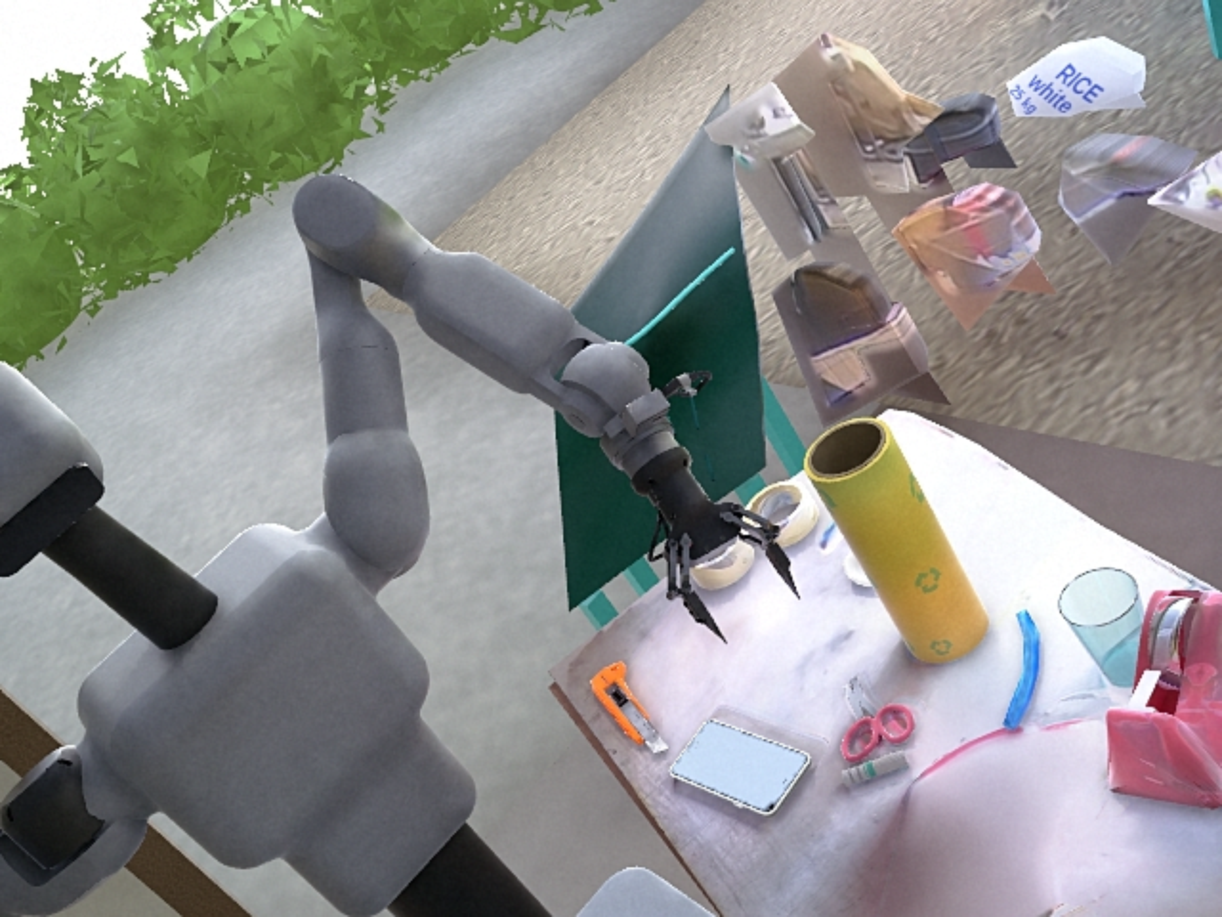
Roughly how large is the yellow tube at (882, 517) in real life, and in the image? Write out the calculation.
True span ≈ 28.1 cm
Endpoints: (834, 426), (958, 659)
Apparent span = √((958 - 834)² + (659 - 426)²) = 264 px
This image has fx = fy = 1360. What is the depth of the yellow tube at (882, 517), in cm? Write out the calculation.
Depth = focal length · true span / apparent span = 1360 · 28.1 / 264 = 144.8 cm
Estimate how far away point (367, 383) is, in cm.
145.2
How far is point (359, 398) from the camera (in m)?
1.446
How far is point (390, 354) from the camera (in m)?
1.480
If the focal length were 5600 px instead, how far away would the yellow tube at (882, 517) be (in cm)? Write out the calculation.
Depth = focal length · true span / apparent span = 5600 · 28.1 / 264 = 596.1 cm
